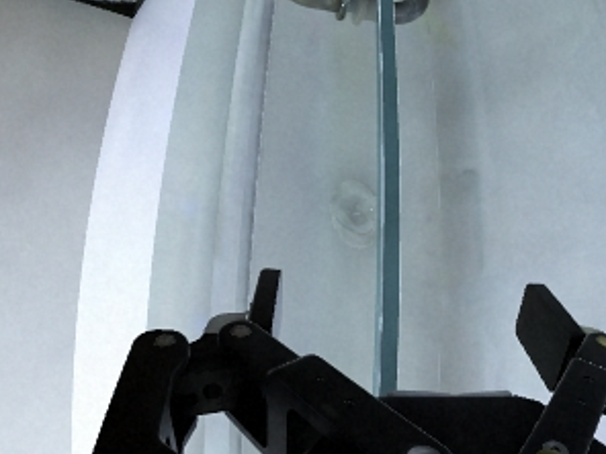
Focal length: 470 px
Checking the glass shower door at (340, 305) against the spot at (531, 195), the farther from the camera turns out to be the spot at (531, 195).
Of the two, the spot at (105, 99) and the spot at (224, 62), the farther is the spot at (105, 99).
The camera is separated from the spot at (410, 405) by 0.091 meters.
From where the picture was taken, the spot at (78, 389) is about 1.288 meters away.
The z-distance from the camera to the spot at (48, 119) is 1.490 meters.
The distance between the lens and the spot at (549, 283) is 1.091 meters.
